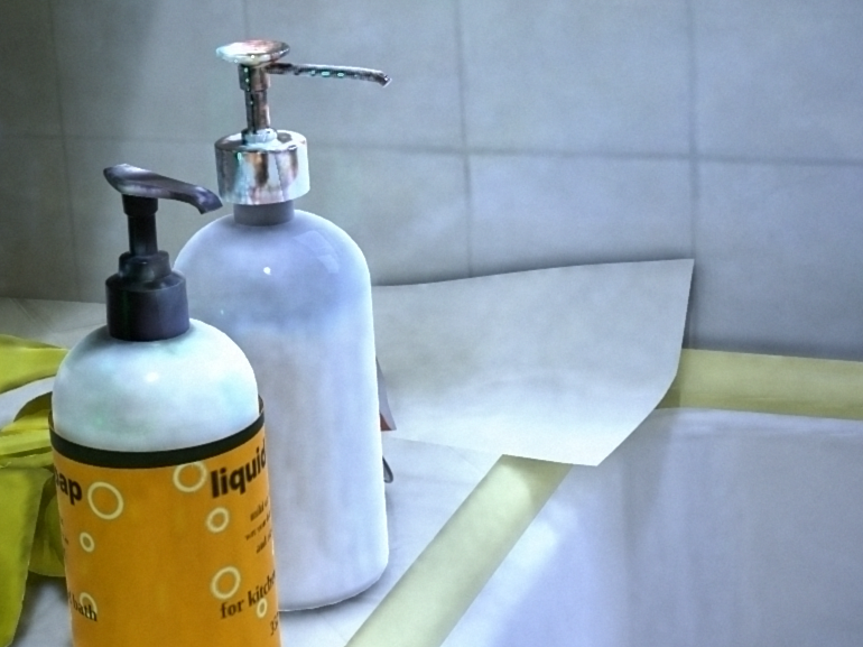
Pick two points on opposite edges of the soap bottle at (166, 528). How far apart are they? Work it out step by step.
Real size ≈ 6.8 cm
Endpoints: (61, 536), (271, 521)
Size in the image = √((271 - 61)² + (536 - 521)²) = 211 px
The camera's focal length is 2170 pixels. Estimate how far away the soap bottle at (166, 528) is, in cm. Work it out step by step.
Distance from the camera = focal length × real size / size in the image = 2170 × 6.8 / 211 = 69.9 cm
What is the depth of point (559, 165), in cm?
102.2
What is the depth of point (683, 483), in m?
0.991
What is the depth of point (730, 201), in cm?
99.2
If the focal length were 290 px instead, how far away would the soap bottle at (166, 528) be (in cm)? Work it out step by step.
Distance from the camera = focal length × real size / size in the image = 290 × 6.8 / 211 = 9.3 cm
